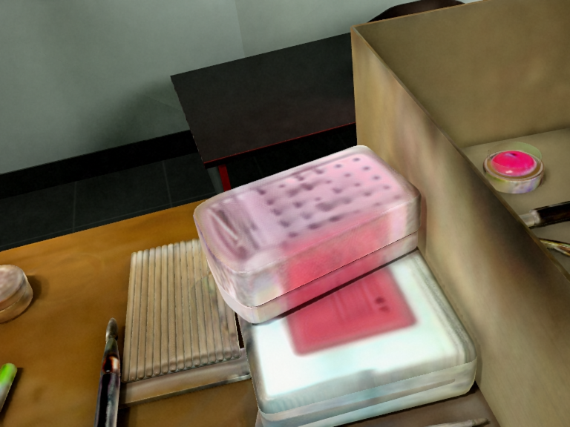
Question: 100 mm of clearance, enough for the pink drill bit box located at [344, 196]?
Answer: yes

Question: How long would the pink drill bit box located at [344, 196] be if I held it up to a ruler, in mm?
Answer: 110 mm

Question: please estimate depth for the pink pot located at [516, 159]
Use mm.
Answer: 395 mm

